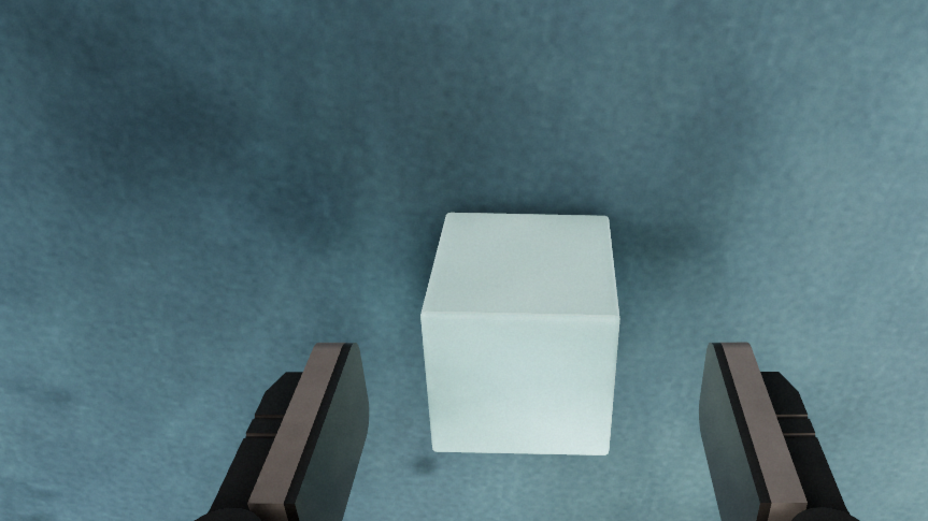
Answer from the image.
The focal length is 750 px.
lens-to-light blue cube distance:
13.4cm.
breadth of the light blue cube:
3.5cm.
